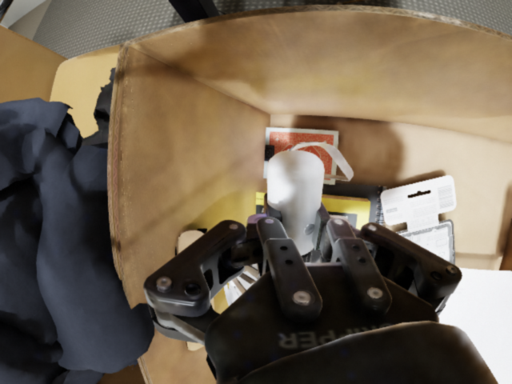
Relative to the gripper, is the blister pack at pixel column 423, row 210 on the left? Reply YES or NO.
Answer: NO
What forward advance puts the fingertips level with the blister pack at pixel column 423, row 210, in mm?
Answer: I'd say 73 mm.
